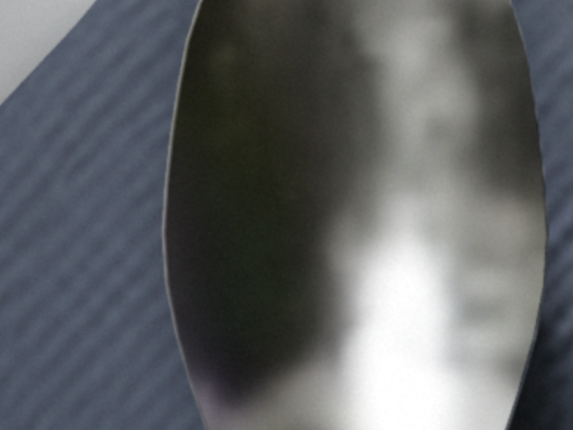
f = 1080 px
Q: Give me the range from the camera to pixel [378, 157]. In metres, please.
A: 0.090 m
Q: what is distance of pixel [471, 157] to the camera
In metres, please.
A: 0.088 m
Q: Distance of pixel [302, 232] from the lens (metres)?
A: 0.089 m
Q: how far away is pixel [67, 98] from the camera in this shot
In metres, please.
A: 0.134 m
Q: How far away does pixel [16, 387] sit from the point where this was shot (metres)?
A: 0.132 m
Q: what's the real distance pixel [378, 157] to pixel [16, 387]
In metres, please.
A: 0.063 m
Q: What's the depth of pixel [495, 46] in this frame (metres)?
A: 0.088 m
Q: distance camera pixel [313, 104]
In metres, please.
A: 0.091 m
